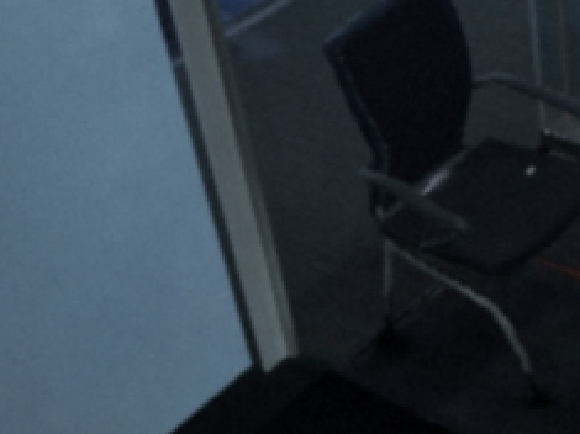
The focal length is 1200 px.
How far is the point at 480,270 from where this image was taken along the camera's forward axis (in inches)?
111.58

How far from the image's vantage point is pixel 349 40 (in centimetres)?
291.3

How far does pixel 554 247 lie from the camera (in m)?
3.507

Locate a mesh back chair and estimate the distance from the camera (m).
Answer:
(415, 70), 3.065 m

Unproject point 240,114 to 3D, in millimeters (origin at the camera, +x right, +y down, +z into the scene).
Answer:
(-117, -246, 2912)

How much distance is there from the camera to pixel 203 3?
9.027 feet

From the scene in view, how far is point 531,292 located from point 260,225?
825 mm

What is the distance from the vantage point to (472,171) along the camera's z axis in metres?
3.189

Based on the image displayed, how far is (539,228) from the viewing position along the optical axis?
115.20 inches

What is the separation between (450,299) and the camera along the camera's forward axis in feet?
11.187

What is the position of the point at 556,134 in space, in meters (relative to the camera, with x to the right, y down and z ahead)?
(0.512, -0.158, 2.272)

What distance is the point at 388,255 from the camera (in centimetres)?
312.4

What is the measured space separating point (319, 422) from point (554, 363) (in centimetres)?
62.6
